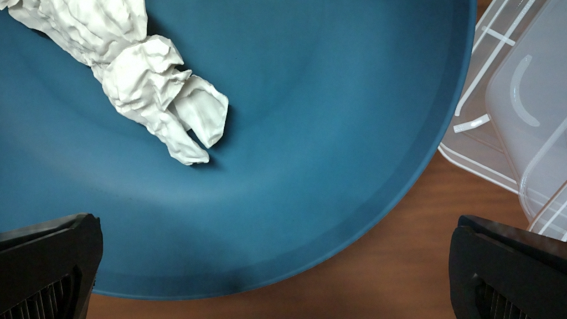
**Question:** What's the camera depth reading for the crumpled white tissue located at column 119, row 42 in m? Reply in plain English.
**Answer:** 0.204 m.

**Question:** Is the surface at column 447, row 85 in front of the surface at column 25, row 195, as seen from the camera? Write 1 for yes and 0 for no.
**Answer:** 1

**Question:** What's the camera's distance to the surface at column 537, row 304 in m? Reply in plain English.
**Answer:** The surface at column 537, row 304 sits about 0.085 m away.

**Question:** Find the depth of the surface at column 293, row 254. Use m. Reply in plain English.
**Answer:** 0.232 m or so.

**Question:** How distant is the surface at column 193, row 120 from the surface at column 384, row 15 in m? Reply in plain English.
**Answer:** I get 0.080 m.

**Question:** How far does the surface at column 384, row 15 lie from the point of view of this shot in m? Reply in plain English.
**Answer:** About 0.222 m.

